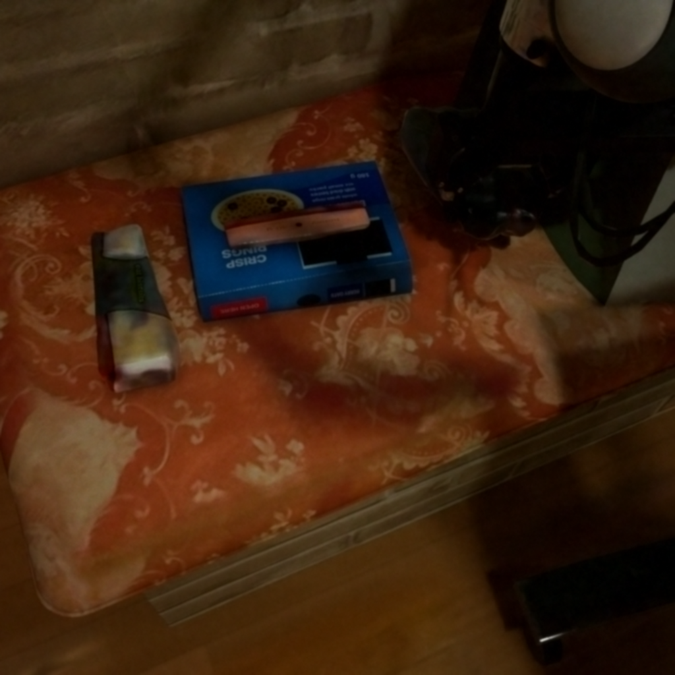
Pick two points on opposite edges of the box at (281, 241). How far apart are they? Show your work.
Real size ≈ 19.4 cm
Edges: (191, 254), (398, 225)
Size in the image = √((398 − 191)² + (254 − 225)²) = 209 px
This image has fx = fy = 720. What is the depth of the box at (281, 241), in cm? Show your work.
Depth = focal length × real size / size in the image = 720 × 19.4 / 209 = 66.8 cm
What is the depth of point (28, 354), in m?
0.610
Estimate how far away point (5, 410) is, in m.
0.581
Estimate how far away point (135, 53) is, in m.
0.699
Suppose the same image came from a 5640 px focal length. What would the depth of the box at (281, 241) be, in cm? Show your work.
Depth = focal length × real size / size in the image = 5640 × 19.4 / 209 = 523.5 cm
